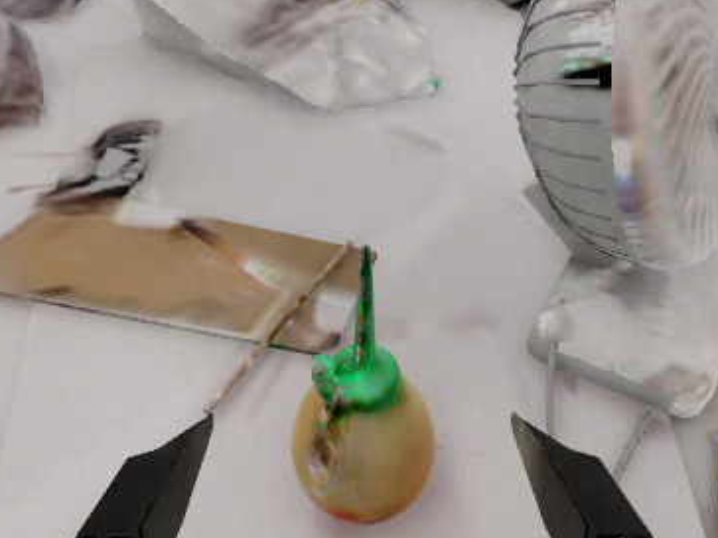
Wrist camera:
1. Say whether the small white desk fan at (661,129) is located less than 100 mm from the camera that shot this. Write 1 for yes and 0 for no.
0
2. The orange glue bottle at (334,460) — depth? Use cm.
It's about 22.4 cm away.
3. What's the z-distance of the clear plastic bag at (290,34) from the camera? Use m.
About 0.502 m from the camera.
